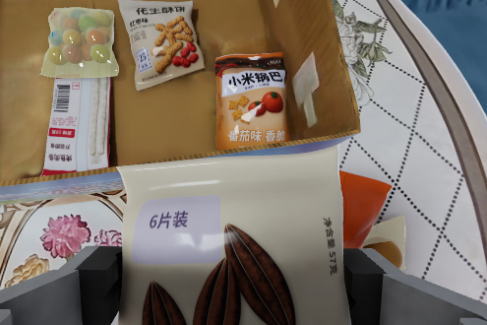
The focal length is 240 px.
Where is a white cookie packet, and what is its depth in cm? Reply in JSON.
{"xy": [171, 24], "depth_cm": 25.2}
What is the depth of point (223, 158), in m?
0.079
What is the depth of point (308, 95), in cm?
21.2
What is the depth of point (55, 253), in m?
0.242
